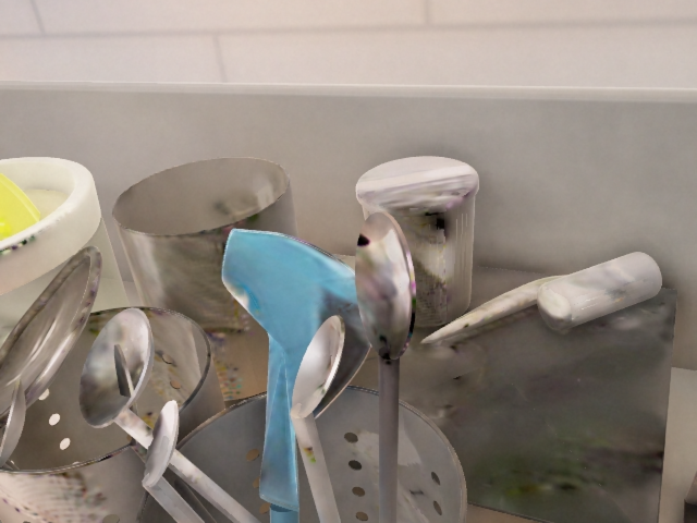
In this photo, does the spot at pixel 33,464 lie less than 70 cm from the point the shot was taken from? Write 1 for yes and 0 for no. 1
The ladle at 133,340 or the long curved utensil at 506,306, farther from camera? long curved utensil
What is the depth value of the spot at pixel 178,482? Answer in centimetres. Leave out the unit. 24.6
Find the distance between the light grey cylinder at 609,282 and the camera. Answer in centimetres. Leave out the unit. 37.4
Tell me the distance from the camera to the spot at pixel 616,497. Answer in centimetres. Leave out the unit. 28.6
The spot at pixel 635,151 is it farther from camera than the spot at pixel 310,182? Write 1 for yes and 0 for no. 0
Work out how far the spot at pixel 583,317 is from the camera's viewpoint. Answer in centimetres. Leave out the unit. 37.1
